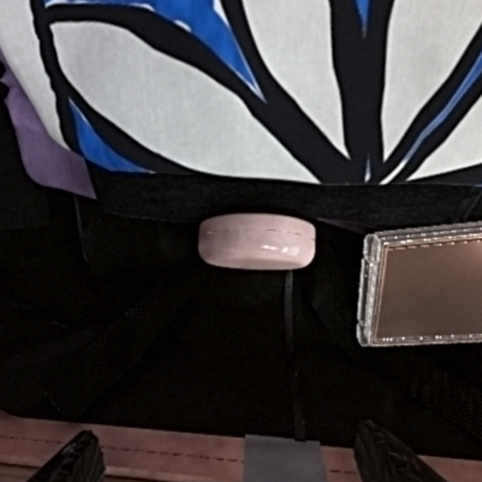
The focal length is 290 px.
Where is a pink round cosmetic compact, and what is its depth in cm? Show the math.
Location: (218, 248)
Edge pixels: (198, 241), (314, 241)
Span in the image = 314 - 198 = 116 px
Real span ≈ 5.3 cm
Depth = focal length · real span / span in the image = 290 · 5.3 / 116 = 13.2 cm
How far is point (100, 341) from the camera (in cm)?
15.2
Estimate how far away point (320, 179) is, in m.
0.09
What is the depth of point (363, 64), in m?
0.08
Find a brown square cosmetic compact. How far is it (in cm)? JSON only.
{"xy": [436, 287], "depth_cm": 13.2}
